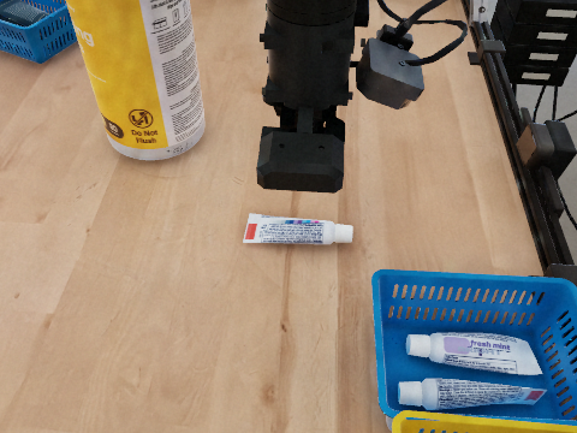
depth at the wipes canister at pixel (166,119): 537 mm.
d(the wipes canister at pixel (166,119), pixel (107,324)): 210 mm.
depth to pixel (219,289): 465 mm.
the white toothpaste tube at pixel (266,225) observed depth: 502 mm.
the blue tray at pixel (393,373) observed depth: 410 mm.
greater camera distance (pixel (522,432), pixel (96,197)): Pixel (96,197).
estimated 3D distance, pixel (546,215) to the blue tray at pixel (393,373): 227 mm.
